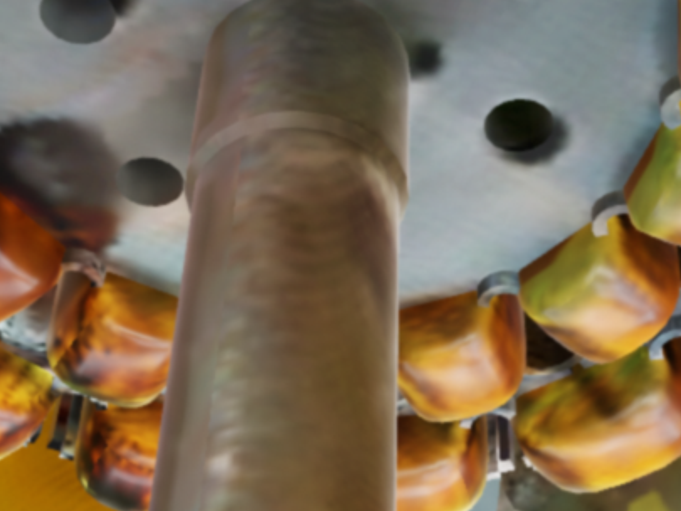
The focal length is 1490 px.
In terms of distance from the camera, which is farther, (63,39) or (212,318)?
(63,39)

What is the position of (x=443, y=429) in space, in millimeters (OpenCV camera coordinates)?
(12, 20, 169)

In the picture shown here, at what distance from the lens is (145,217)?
0.491ft

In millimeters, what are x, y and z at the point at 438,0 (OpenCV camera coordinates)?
(9, -22, 130)

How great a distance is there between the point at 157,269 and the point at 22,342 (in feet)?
0.058

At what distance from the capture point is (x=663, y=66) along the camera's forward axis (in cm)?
13.4

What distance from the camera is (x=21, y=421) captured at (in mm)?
162

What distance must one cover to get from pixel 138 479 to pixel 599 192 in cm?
6.1

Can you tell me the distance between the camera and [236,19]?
13.0 cm

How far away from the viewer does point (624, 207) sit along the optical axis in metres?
0.144

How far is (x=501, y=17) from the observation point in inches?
5.14

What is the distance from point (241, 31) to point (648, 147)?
41 mm

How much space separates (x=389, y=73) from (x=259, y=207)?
0.85 inches

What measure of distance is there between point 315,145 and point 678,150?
0.038 metres

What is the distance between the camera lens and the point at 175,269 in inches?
6.10

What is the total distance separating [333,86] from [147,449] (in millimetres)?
61

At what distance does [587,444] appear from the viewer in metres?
0.160

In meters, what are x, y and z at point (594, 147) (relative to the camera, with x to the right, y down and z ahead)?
(0.024, -0.010, 0.141)

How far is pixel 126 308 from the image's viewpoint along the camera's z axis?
0.154 meters
